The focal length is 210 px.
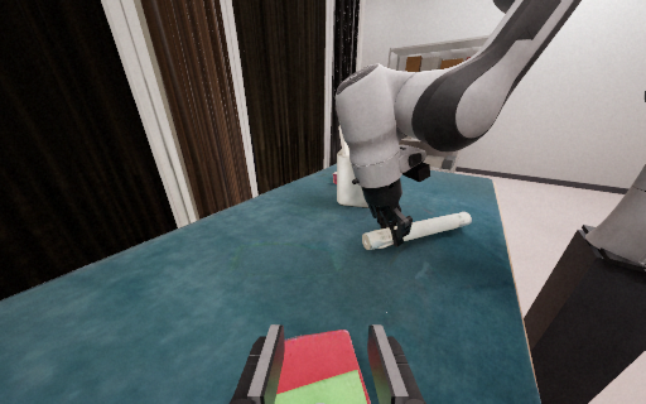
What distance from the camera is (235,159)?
3.451 ft

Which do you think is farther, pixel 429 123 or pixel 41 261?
pixel 41 261

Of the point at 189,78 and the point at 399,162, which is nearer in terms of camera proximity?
the point at 399,162

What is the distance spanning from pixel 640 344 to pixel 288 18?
1.640 m

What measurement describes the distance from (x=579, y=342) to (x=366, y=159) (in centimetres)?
73.7

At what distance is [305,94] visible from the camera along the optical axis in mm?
1236

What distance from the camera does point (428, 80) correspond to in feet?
0.877

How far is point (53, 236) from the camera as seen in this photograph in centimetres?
55.3

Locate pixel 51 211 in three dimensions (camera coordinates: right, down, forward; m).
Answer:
(-0.700, 0.024, 0.532)

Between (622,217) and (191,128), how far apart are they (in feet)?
3.794

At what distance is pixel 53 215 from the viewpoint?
0.537m

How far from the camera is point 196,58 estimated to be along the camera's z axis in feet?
2.377

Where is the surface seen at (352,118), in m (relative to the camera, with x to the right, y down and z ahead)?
(0.044, -0.124, 0.307)

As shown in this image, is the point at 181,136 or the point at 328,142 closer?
the point at 181,136

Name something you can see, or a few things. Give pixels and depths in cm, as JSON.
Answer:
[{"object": "long white cylinder", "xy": [435, 226], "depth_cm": 49.6}]

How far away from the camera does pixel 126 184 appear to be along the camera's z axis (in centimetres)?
57.5

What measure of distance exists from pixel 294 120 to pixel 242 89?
0.320 metres

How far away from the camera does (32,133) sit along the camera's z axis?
469 millimetres
